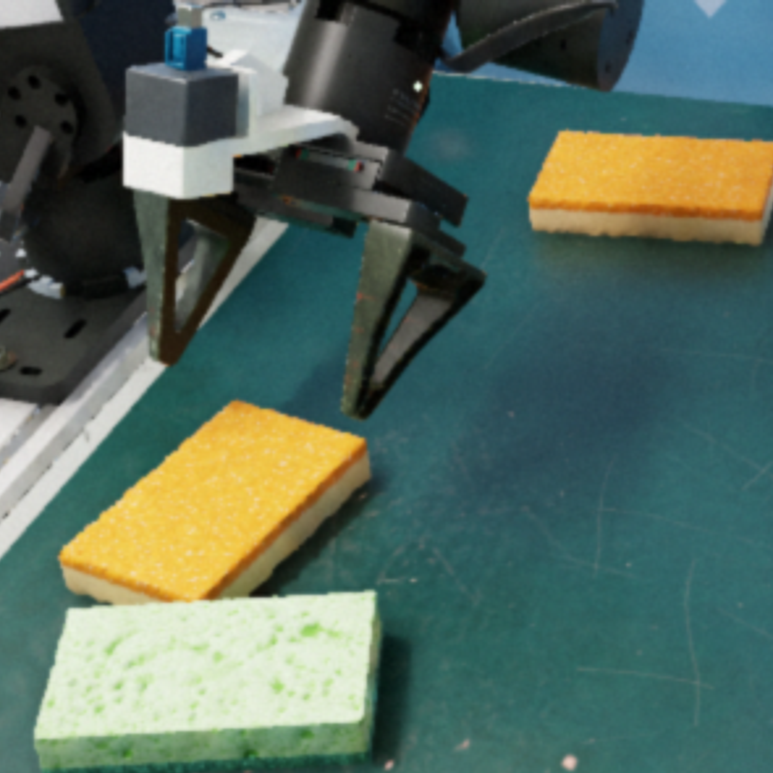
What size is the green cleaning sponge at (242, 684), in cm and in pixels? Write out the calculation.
Physical size: about 11.7 cm
Edge pixels: (45, 695), (376, 677)
Apparent size = sqrt((376 - 45)^2 + (695 - 677)^2) = 331 px
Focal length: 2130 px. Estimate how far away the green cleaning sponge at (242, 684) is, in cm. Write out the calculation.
Depth = focal length * physical size / apparent size = 2130 * 11.7 / 331 = 75.3 cm
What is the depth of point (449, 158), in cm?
110.0
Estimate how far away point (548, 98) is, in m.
1.149
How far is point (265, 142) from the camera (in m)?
0.782
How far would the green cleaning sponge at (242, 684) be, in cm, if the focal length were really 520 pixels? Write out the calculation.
Depth = focal length * physical size / apparent size = 520 * 11.7 / 331 = 18.4 cm
